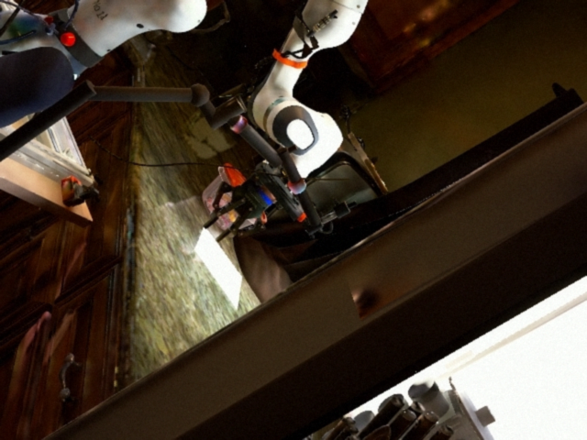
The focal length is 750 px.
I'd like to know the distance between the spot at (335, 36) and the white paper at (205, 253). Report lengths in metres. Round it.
0.5
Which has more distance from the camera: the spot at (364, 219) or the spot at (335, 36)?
spot at (364, 219)
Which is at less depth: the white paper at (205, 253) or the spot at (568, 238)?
spot at (568, 238)
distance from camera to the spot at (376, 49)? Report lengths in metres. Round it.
2.6
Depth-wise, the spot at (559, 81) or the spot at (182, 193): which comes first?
spot at (182, 193)
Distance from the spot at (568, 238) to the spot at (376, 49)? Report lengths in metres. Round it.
2.0
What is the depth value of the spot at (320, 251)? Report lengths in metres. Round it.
1.9
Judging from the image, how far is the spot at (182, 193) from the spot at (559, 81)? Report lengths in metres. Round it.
1.1
